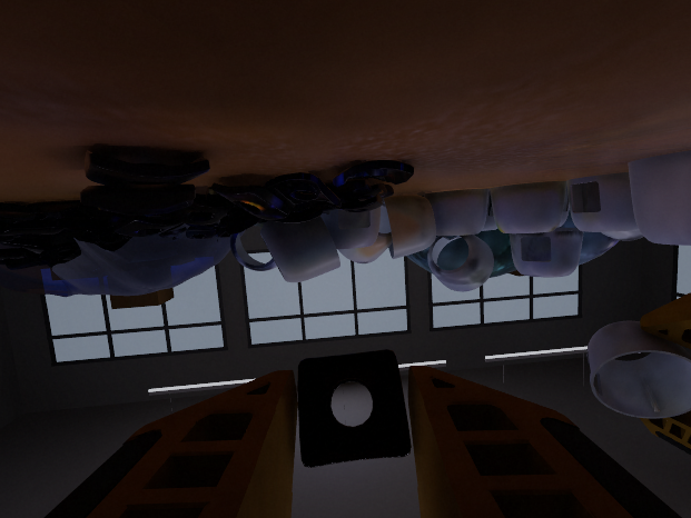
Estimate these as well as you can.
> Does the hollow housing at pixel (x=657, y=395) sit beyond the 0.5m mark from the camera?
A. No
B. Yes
A. No
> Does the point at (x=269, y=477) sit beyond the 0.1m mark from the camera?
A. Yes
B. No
B. No
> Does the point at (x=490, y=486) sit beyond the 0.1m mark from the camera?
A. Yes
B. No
B. No
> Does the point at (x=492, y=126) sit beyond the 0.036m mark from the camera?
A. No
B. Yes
B. Yes
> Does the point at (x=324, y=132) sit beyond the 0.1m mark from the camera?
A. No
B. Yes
A. No
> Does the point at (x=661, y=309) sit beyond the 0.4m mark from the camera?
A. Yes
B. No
B. No
